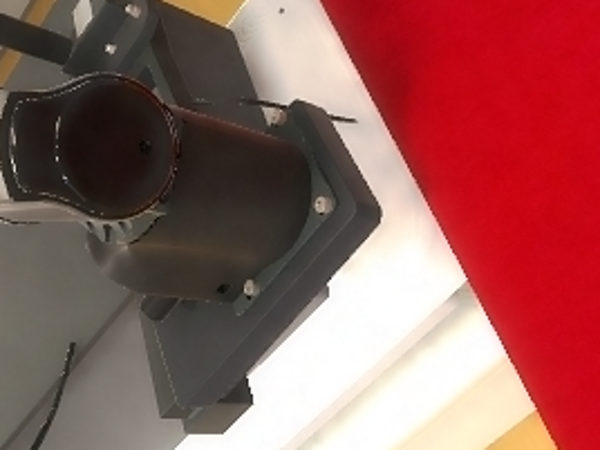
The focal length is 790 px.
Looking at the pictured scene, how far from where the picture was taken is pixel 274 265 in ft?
1.436

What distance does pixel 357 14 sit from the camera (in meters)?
0.528

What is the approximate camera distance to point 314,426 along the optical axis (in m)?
1.057

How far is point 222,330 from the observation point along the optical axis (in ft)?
1.540

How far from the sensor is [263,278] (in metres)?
0.443

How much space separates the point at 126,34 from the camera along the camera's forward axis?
671 millimetres

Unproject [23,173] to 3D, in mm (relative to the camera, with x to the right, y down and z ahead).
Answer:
(-103, -20, 314)

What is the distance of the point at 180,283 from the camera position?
1.400ft

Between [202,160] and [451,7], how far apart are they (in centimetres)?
18.6

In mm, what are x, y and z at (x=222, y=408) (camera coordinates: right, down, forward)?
(-48, 119, 540)

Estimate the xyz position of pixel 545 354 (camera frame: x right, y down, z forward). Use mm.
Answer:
(117, 62, 367)

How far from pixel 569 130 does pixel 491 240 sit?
0.231 ft

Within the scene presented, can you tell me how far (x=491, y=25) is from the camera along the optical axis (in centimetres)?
43.1

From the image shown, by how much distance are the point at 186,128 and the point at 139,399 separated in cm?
46.9

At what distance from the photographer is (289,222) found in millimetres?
417
